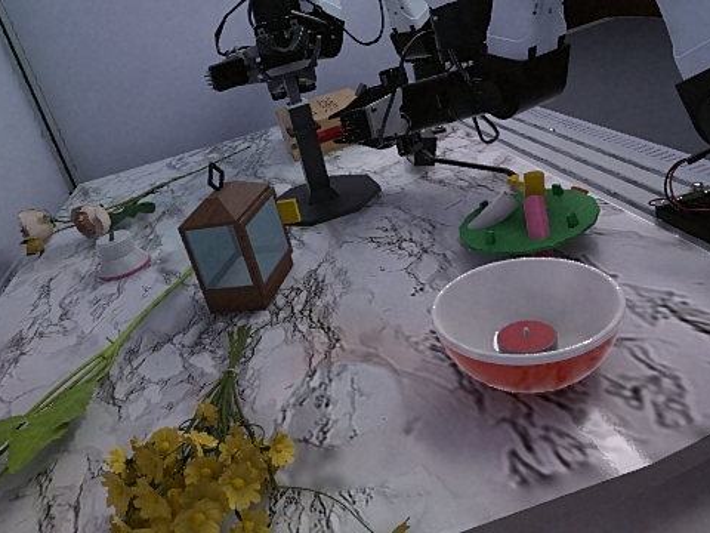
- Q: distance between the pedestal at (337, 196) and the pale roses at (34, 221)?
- 447 mm
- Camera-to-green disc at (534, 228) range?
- 525 mm
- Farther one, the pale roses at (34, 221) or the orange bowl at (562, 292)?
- The pale roses
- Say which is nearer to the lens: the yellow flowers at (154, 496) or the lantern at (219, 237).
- The yellow flowers
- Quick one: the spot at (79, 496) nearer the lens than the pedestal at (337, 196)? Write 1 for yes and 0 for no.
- 1
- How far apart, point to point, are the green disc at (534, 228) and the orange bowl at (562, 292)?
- 105 mm
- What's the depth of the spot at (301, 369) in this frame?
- 476 mm
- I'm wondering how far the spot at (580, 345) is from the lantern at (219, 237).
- 329 mm
